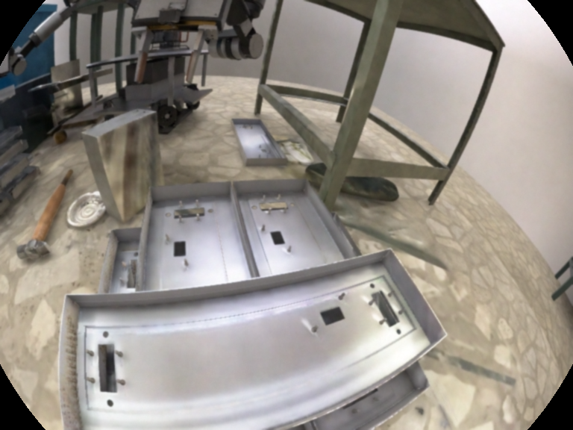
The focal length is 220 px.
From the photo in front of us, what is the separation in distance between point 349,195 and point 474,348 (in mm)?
564

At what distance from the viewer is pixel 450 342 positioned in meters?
0.338

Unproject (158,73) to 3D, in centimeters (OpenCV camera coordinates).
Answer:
(-51.4, -56.7, 66.3)

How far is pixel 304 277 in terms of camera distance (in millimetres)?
234

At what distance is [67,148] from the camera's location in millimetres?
574

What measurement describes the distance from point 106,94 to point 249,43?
5.372 ft

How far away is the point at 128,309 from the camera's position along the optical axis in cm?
16.7

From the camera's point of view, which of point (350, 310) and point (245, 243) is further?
point (245, 243)

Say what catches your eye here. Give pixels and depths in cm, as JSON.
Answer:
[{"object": "steel channel", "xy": [229, 378], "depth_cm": 14.8}, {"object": "metal block", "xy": [124, 142], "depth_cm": 33.5}, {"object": "hammer", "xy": [36, 244], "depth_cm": 25.4}, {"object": "metal channel", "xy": [256, 139], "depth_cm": 83.4}, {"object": "rectangular metal tray", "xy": [221, 262], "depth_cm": 26.9}, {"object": "round shallow dish", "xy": [90, 216], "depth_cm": 39.2}]

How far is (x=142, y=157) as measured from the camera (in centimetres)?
39.8

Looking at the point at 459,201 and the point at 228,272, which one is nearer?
the point at 228,272

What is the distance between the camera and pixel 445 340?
34.1 cm

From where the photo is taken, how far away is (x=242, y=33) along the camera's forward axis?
41.0 centimetres

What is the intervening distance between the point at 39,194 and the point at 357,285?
0.880m

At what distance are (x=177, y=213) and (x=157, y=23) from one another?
39.2cm

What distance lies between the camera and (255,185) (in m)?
0.376

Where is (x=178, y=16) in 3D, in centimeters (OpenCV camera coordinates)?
(-14.3, -26.3, 18.7)

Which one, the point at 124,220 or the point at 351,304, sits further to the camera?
the point at 124,220
